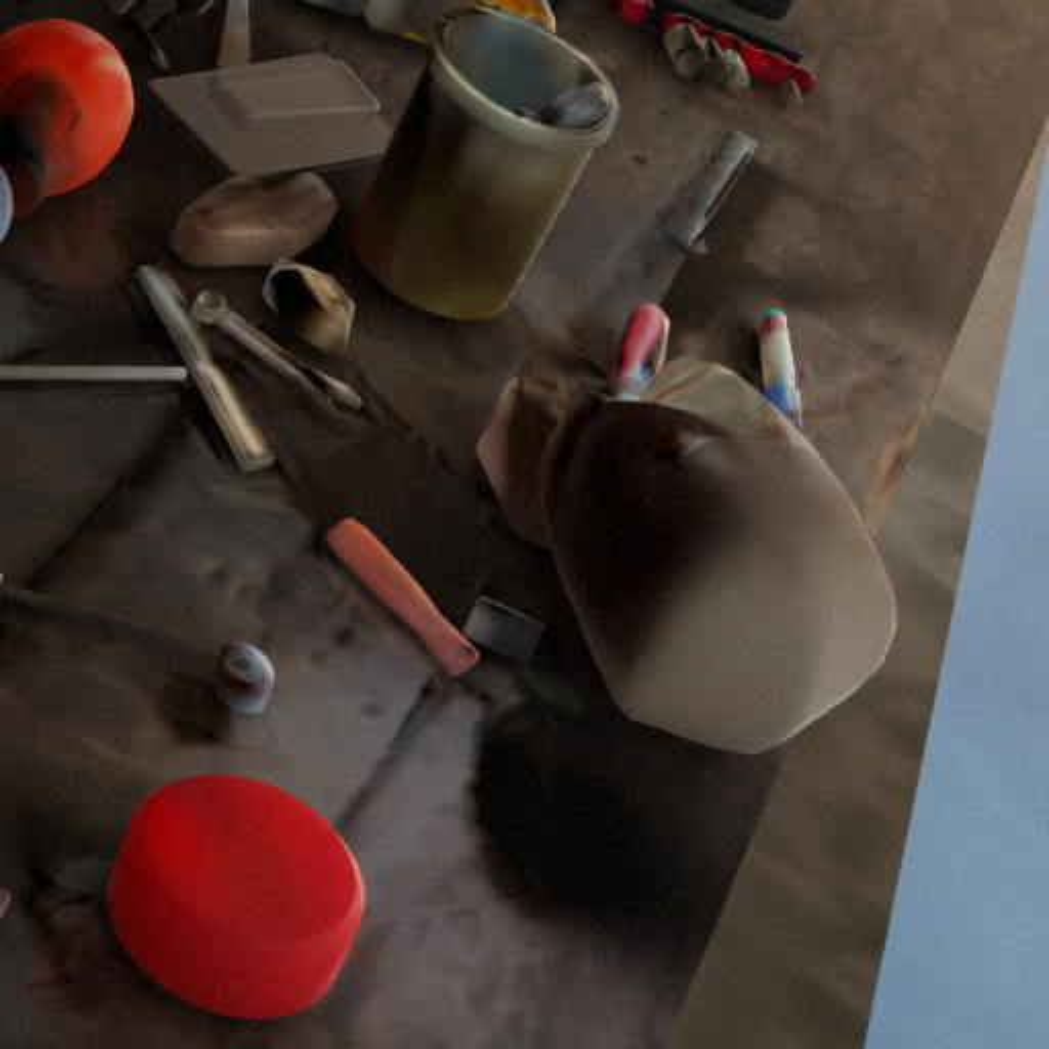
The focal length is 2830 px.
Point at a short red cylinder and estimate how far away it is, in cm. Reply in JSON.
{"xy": [244, 904], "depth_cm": 108.9}
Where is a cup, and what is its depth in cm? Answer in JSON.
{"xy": [476, 193], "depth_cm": 147.2}
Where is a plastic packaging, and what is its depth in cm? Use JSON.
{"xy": [334, 115], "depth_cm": 161.0}
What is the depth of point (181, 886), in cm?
108.1
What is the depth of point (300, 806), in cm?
114.2
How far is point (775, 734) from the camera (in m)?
1.312
